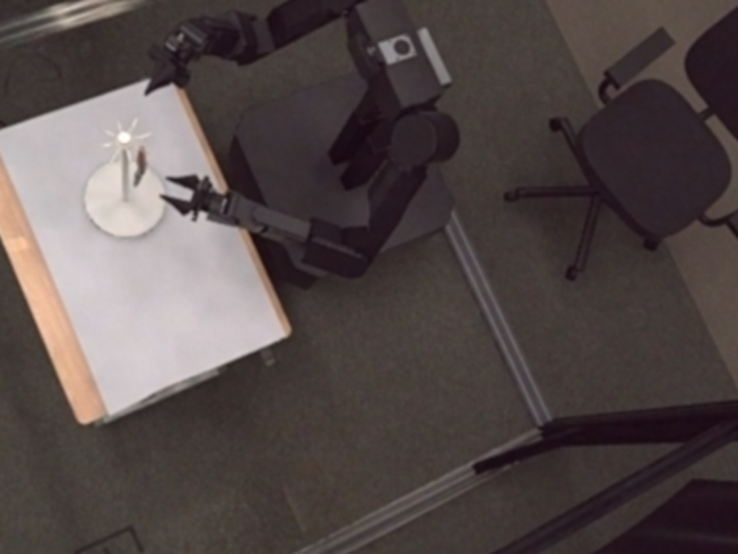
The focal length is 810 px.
[request] Identify the one closer to the camera: the white hook stand at (114, 212) or the spot at (529, 254).
A) the spot at (529, 254)
B) the white hook stand at (114, 212)
[reply] B)
[request] what depth is the spot at (59, 64) at
A) 28 feet
B) 9 feet
C) 5 feet
D) 16 feet
[reply] B)
[request] What's the camera depth reading for the spot at (678, 127)?
A) 19 feet
B) 28 feet
C) 13 feet
D) 9 feet
[reply] D)
[request] I need to know which is nearer the camera, the spot at (189, 116) or the spot at (28, 101).
A) the spot at (189, 116)
B) the spot at (28, 101)
[reply] A)
[request] How far off is the spot at (130, 34) from whoever took this picture?
A) 9 feet
B) 5 feet
[reply] A)
[request] Checking: how far is the spot at (59, 64) from the white hook stand at (114, 212)?
A) 12 feet
B) 3 feet
C) 24 feet
D) 6 feet
[reply] B)
[request] For the log: distance between the spot at (392, 359) and the spot at (130, 34)?
A) 3 feet
B) 5 feet
[reply] B)
[request] Compute the depth of the spot at (392, 359) in camera coordinates.
A) 9 feet
B) 6 feet
[reply] A)
